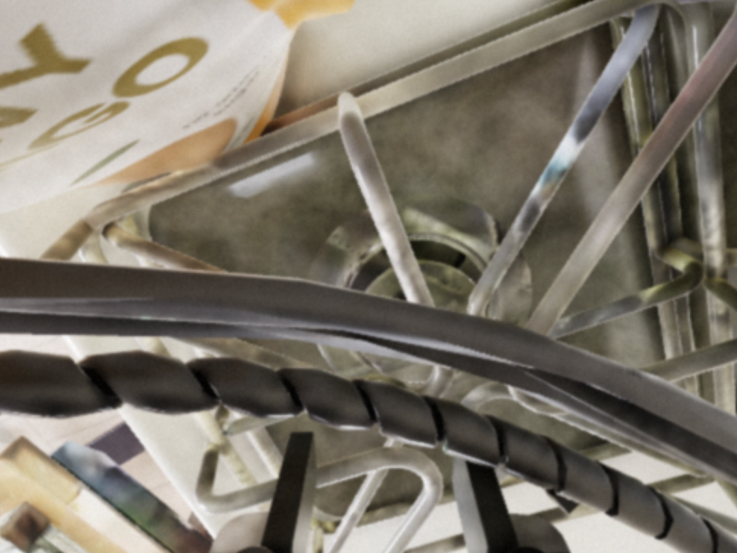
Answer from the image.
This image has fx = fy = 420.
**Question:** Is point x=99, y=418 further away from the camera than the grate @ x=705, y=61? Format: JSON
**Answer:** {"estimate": true}

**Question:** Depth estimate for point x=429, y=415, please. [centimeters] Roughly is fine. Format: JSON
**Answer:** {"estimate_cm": 9}

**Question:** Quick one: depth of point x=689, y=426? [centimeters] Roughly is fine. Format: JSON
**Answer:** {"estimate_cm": 6}

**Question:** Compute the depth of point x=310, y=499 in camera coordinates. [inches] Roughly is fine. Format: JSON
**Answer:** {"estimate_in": 5}

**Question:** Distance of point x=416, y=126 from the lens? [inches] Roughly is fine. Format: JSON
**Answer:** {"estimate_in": 7}

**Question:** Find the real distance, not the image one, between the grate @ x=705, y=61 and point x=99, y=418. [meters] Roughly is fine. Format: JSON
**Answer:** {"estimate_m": 1.65}

